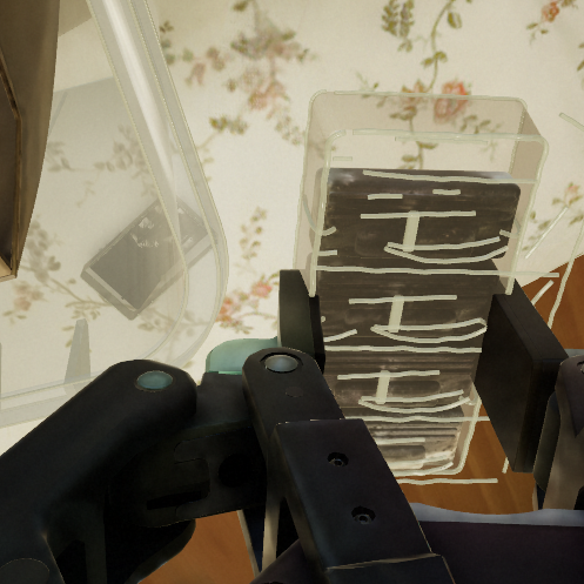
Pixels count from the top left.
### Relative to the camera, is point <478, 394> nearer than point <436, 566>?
No.

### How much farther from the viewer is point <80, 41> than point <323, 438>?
341 millimeters.

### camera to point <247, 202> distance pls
490 millimeters.

